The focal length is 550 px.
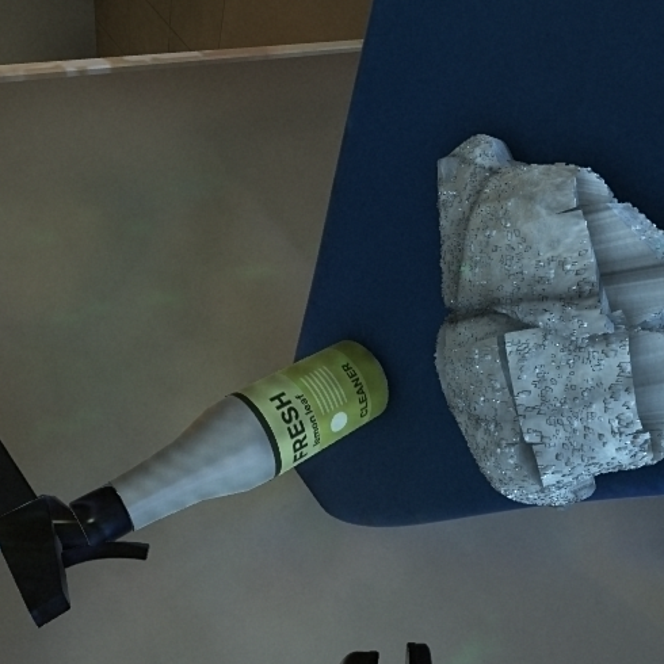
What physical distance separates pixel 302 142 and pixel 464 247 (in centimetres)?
75.7

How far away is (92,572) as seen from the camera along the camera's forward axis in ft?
1.56

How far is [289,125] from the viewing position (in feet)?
3.16

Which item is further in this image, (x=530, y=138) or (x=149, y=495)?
(x=149, y=495)

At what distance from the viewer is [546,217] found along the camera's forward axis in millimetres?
208

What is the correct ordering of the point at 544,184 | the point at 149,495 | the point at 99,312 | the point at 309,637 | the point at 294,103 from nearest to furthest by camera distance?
the point at 544,184, the point at 149,495, the point at 309,637, the point at 99,312, the point at 294,103

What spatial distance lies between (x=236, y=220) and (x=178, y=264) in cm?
12.3

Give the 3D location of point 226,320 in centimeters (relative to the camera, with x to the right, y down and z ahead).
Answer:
(-12.9, -1.3, 68.0)

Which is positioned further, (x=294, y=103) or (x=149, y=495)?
(x=294, y=103)

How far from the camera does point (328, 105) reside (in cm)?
103.7

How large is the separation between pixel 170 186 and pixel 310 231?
0.21 meters

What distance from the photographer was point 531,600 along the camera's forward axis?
574 mm

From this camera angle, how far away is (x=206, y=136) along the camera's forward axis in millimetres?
879

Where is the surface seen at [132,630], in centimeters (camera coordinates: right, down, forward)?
(-17.0, 25.5, 45.9)

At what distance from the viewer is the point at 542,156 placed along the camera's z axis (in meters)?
0.25

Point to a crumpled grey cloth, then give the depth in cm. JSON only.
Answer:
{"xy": [545, 342], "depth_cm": 21.2}

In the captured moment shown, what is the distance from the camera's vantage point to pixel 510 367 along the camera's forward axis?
0.729 ft

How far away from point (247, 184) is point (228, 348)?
302 mm
